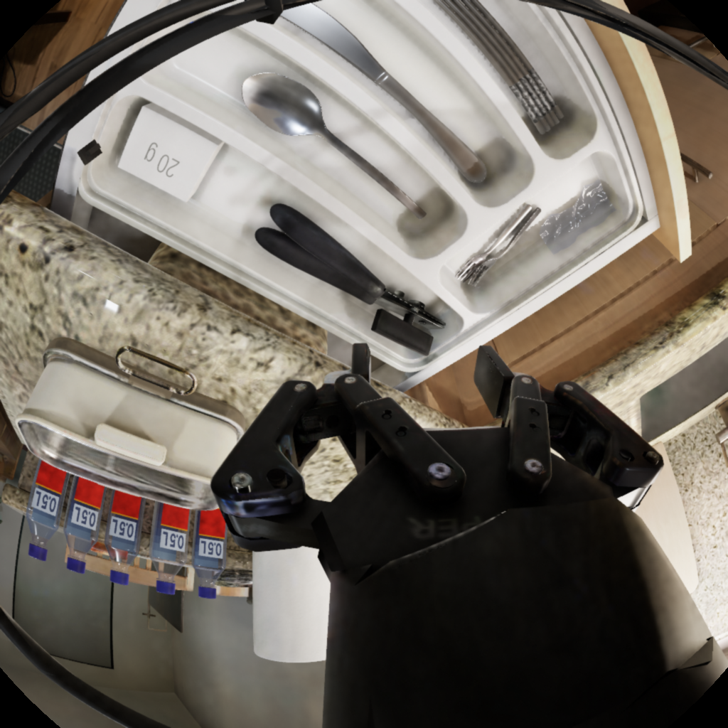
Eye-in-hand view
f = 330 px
Compare the depth of the table knife at (x=323, y=30) and the lid at (x=136, y=379). Which is farther?
lid
How far is the black handled utensil at (x=320, y=249) from me, looking through this camera (cm)?
24.7
What is the distance between the camera and the teaspoon at (x=281, y=110) (cm)?
16.9
I wonder if the point at (x=476, y=379) is further away from the camera than the point at (x=271, y=200).
No
What is the distance between the camera and the point at (x=457, y=323) (cm)?
32.1
How long would a straight line from the rectangular container at (x=102, y=411) to the steel chopstick at (x=530, y=79) be (cm)?
37.7
Which has the larger depth value, the point at (x=724, y=373) or the steel chopstick at (x=530, y=79)?
point at (x=724, y=373)
